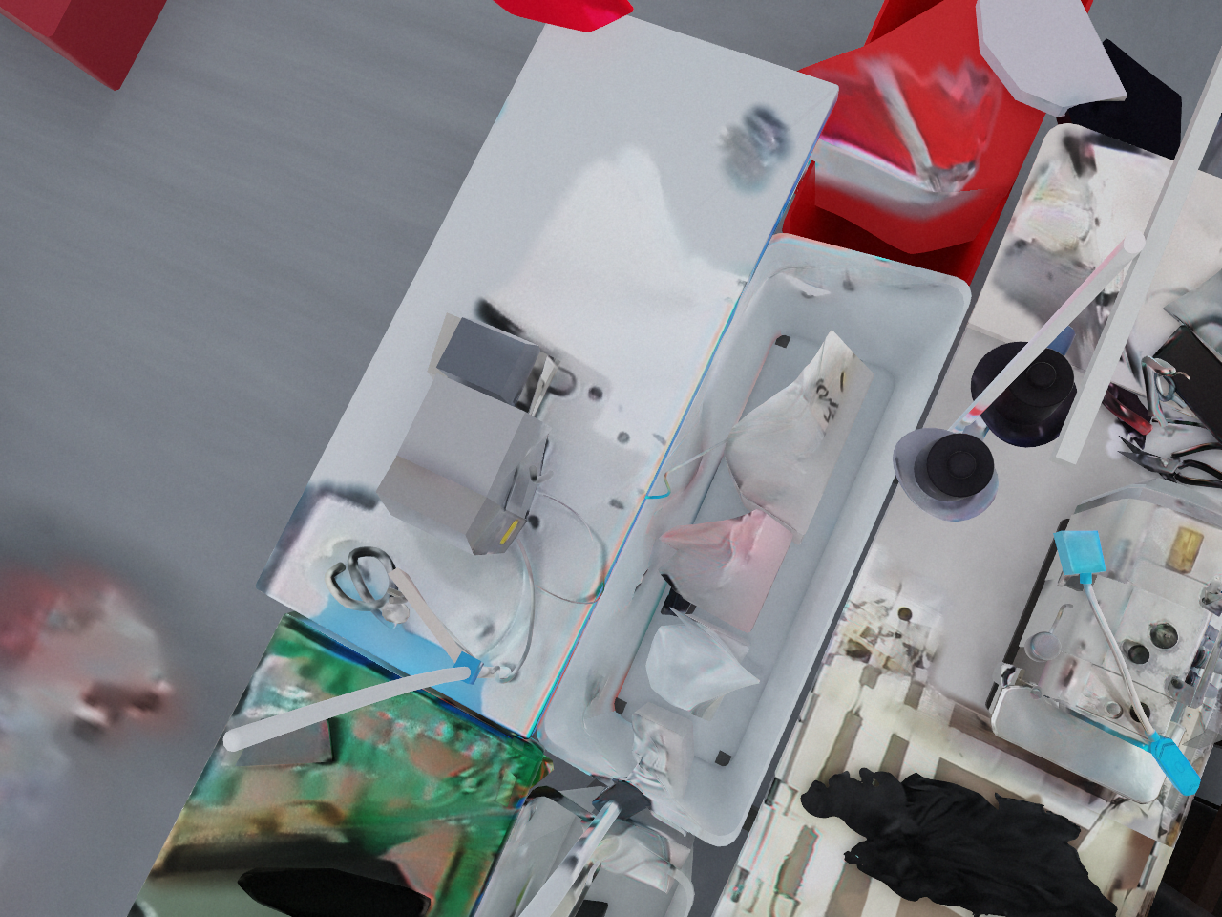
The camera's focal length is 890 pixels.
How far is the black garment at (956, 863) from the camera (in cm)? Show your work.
Real size ≈ 16.2 cm
Endpoints: (946, 905), (974, 791)
Size in the image = sqrt((974 - 946)^2 + (905 - 791)^2) = 117 px
Depth = focal length * real size / size in the image = 890 * 16.2 / 117 = 123.2 cm
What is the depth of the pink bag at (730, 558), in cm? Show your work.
Real size ≈ 19.9 cm
Endpoints: (673, 527), (773, 582)
Size in the image = sqrt((773 - 673)^2 + (582 - 527)^2) = 114 px
Depth = focal length * real size / size in the image = 890 * 19.9 / 114 = 155.4 cm
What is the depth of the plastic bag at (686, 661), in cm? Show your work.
Real size ≈ 16.0 cm
Endpoints: (651, 644), (741, 687)
Size in the image = sqrt((741 - 651)^2 + (687 - 644)^2) = 100 px
Depth = focal length * real size / size in the image = 890 * 16.0 / 100 = 142.4 cm
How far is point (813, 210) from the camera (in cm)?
180.1
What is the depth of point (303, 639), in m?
1.499
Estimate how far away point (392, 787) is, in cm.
142.5
